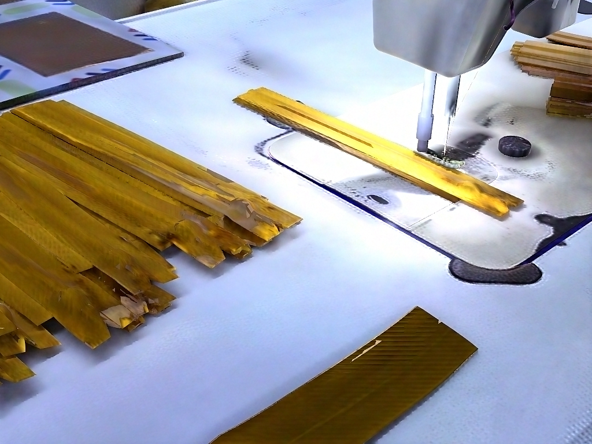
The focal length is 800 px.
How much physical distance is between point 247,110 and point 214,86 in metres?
0.048

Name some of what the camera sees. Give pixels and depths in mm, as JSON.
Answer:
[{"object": "golden-brown strips", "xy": [134, 156], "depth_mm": 482}, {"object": "short dark cylinder", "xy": [515, 145], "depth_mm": 502}]

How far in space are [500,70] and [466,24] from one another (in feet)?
0.753

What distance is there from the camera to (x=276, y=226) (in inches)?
16.37

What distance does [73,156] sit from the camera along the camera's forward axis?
1.582ft

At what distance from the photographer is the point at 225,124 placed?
53.6 centimetres

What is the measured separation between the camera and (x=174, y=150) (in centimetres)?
50.4

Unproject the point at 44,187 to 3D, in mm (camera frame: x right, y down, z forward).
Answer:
(-141, -20, 448)

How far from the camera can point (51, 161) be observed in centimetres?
47.2

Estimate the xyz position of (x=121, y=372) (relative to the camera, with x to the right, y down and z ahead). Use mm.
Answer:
(-73, 63, 336)

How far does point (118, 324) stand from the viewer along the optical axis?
0.348 metres

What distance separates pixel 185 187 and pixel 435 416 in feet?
0.663

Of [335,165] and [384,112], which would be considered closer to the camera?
[335,165]

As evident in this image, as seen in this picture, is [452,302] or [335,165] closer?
[452,302]

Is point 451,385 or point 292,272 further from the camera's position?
point 292,272

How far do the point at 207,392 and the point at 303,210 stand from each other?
0.485ft

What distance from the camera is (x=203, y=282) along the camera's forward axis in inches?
15.32

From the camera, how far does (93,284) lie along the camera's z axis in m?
0.368
